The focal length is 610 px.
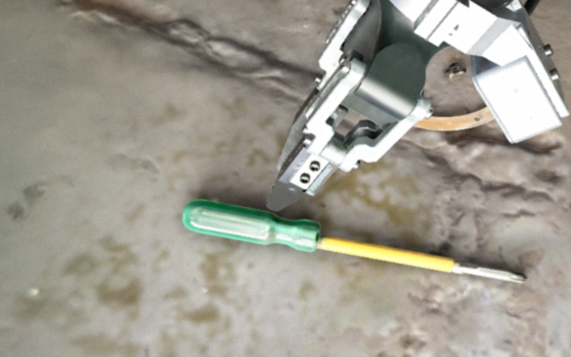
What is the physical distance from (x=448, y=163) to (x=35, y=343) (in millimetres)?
285

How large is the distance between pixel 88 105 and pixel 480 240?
27.6cm

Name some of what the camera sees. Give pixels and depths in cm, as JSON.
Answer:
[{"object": "green handled screwdriver", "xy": [285, 231], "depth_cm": 36.8}, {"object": "tan gasket ring", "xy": [461, 125], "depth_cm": 41.1}]

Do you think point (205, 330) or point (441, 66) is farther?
point (441, 66)

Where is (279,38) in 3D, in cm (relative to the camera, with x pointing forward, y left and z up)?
(44.5, 0.4, 10.3)

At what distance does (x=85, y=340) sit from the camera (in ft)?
1.19

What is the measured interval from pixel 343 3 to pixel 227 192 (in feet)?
0.57

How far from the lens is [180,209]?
15.38 inches

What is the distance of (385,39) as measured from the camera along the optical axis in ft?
0.79

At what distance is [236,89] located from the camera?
0.42 metres

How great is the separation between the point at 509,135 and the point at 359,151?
0.07 m

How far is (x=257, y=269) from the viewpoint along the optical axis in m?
0.38

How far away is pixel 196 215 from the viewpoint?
36.6 cm

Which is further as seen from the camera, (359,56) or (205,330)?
(205,330)

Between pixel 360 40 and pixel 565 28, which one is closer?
pixel 360 40

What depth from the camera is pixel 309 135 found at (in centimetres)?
27.4

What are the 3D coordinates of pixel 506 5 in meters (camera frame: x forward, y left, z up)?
(0.238, -0.086, 0.068)

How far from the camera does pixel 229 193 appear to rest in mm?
395
